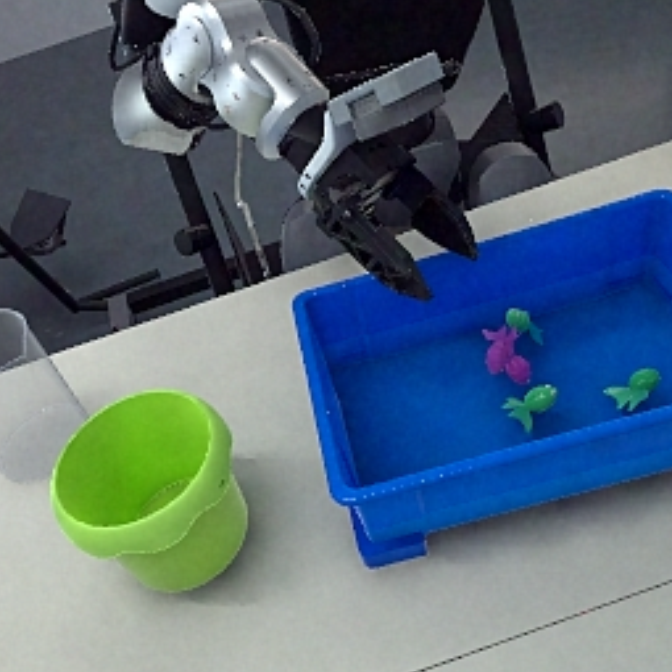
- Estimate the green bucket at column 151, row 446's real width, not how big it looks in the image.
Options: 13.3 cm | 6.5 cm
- 13.3 cm
